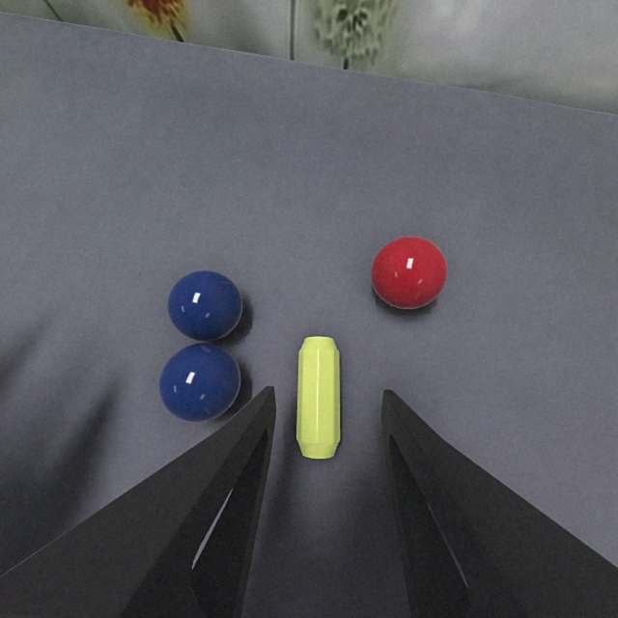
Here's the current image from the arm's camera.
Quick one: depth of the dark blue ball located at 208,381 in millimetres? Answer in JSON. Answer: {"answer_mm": 113}
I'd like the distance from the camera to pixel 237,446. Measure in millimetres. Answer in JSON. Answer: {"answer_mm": 66}
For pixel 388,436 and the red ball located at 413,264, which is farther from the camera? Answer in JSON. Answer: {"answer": "red ball located at 413,264"}
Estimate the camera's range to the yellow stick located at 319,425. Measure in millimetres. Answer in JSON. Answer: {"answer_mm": 117}
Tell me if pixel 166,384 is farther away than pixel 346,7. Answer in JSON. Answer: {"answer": false}
